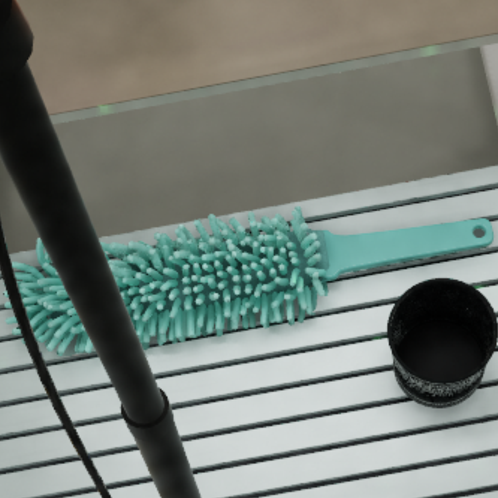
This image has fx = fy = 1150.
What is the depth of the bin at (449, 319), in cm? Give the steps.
Real size ~ 8.4 cm
Opposite edges: (388, 343), (496, 343)
Size in pixels = 496 - 388 = 108 px
Depth = focal length * real size / size in pixels = 1150 * 8.4 / 108 = 89.4 cm
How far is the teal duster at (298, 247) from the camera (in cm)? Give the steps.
Real size ~ 9.2 cm
Opposite edges: (292, 211), (309, 313)
Size in pixels = sqrt((309 - 292)**2 + (313 - 211)**2) = 103 px
Depth = focal length * real size / size in pixels = 1150 * 9.2 / 103 = 102.7 cm
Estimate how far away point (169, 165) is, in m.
1.839
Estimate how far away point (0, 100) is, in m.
0.356
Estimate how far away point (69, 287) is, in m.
0.471
